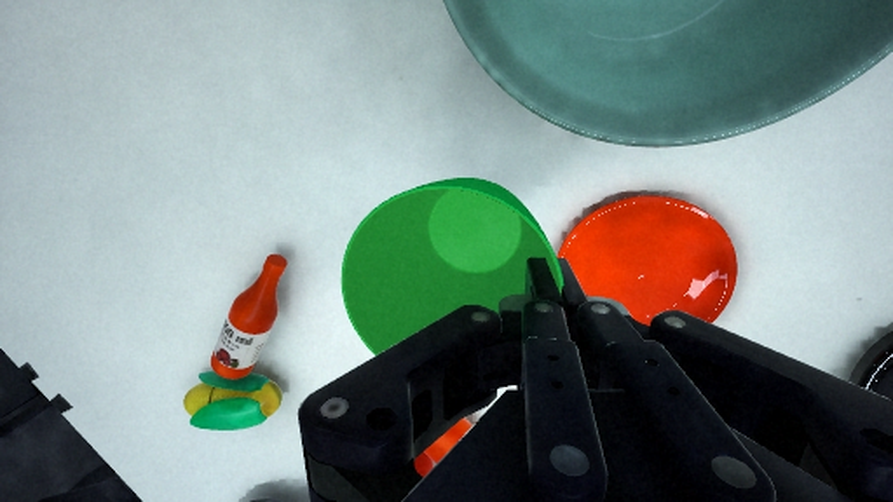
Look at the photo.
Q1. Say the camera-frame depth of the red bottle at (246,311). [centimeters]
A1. 30.7 centimeters

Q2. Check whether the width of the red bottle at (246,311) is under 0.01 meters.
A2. No

